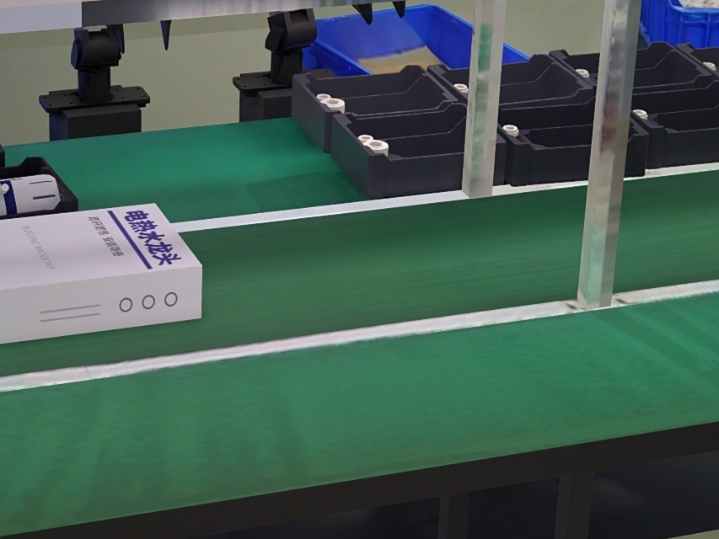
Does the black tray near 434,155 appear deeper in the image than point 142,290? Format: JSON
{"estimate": true}

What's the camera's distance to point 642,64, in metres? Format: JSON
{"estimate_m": 4.5}

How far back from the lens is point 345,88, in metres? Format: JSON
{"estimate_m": 4.3}

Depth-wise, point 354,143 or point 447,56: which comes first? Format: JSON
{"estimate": "point 354,143"}

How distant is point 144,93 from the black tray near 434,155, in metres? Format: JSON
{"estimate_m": 0.7}

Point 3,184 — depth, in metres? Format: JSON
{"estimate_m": 3.7}

